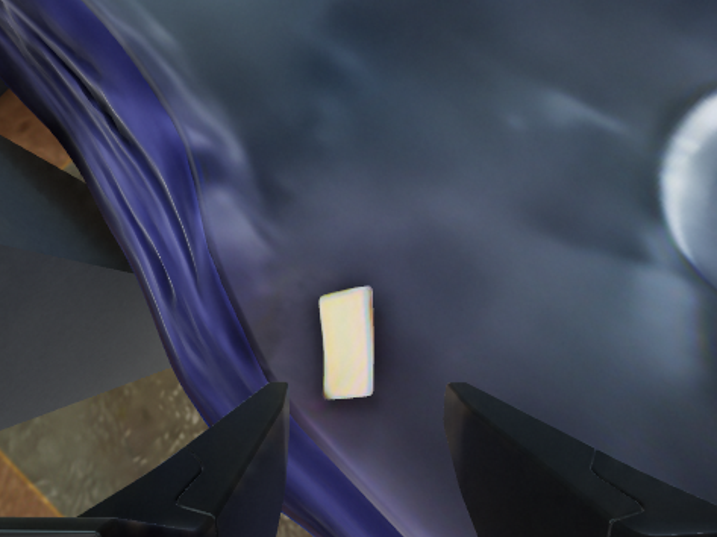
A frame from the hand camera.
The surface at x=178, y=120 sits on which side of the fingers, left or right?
left
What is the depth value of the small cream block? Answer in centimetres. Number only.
15.0
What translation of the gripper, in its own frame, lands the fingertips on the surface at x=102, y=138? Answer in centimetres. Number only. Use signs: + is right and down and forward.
(-10.3, -5.6, 12.0)
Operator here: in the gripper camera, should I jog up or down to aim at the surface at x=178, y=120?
up
